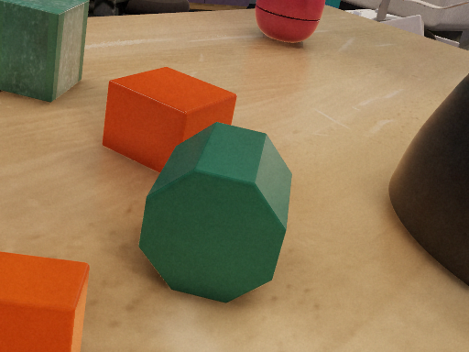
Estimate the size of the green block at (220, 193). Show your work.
Actual size ~ 5.0 cm
Opposite edges: (195, 295), (238, 126)
Size in the image = sqrt((238 - 195)**2 + (295 - 126)**2) = 174 px
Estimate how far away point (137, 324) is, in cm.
15.6
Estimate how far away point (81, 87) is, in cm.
29.9
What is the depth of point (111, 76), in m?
0.322
